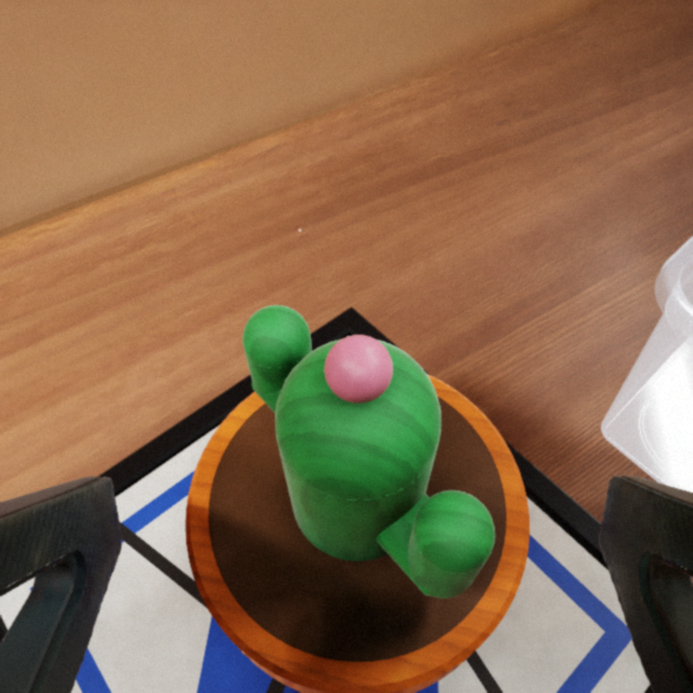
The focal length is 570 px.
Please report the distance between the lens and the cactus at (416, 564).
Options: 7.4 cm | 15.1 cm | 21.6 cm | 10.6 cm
7.4 cm
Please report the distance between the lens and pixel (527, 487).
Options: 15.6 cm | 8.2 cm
15.6 cm
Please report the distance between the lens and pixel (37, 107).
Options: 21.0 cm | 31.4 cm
31.4 cm
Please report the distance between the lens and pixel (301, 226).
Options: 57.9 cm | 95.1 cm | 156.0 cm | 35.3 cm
35.3 cm
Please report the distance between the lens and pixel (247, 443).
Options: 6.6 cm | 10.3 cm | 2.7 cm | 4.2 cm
10.3 cm
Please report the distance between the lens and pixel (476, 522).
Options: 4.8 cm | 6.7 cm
6.7 cm
